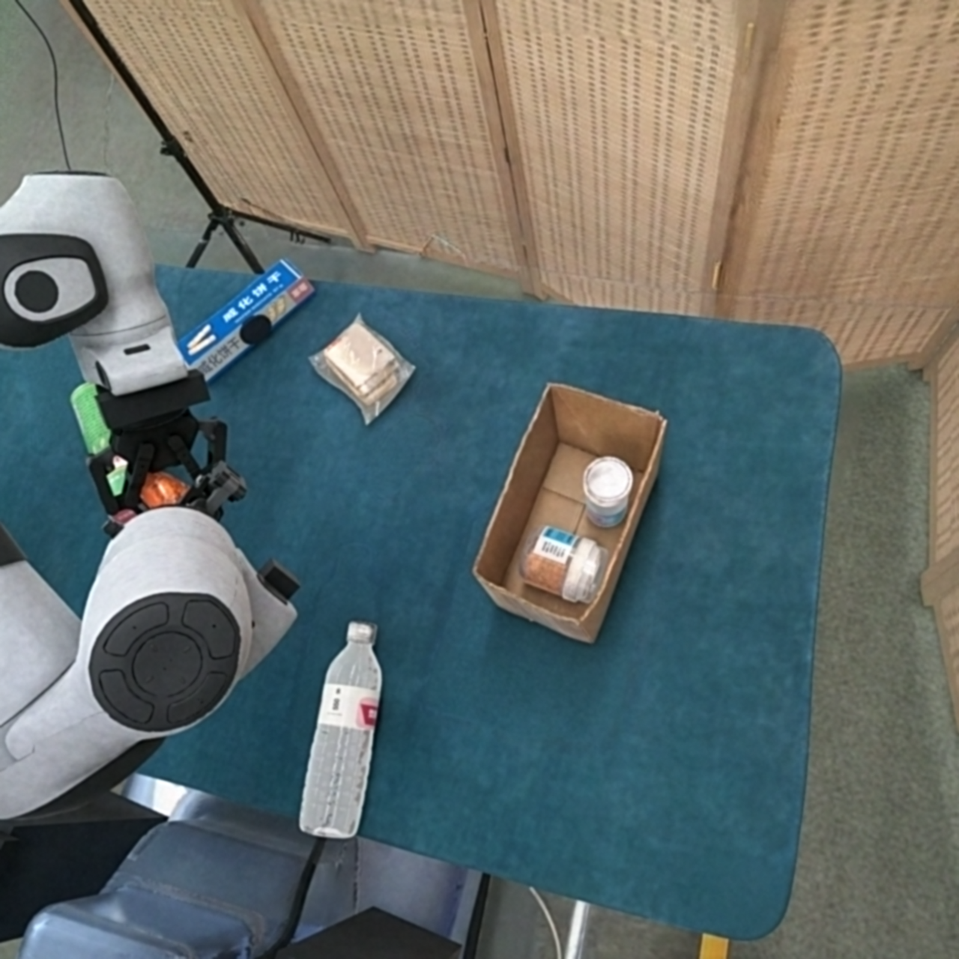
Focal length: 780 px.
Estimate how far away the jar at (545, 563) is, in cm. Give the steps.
True size ≈ 6.8 cm
Opposite edges: (537, 587), (557, 529)
Apparent size = sqrt((557 - 537)^2 + (587 - 529)^2) = 61 px
Distance from the camera = focal length * true size / apparent size = 780 * 6.8 / 61 = 87.0 cm
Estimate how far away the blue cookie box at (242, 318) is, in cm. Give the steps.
True size ≈ 6.6 cm
Opposite edges: (229, 302), (260, 341)
Apparent size = sqrt((260 - 229)^2 + (341 - 302)^2) = 50 px
Distance from the camera = focal length * true size / apparent size = 780 * 6.6 / 50 = 103.0 cm
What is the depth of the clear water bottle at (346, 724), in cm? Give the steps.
True size ≈ 20.0 cm
Opposite edges: (326, 836), (361, 641)
Apparent size = sqrt((361 - 326)^2 + (836 - 641)^2) = 198 px
Distance from the camera = focal length * true size / apparent size = 780 * 20.0 / 198 = 78.8 cm
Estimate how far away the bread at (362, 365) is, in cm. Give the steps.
True size ≈ 11.2 cm
Opposite edges: (336, 338), (393, 398)
Apparent size = sqrt((393 - 336)^2 + (398 - 338)^2) = 83 px
Distance from the camera = focal length * true size / apparent size = 780 * 11.2 / 83 = 105.3 cm
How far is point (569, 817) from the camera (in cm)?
81.6
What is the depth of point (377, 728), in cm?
88.4
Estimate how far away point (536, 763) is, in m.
0.841
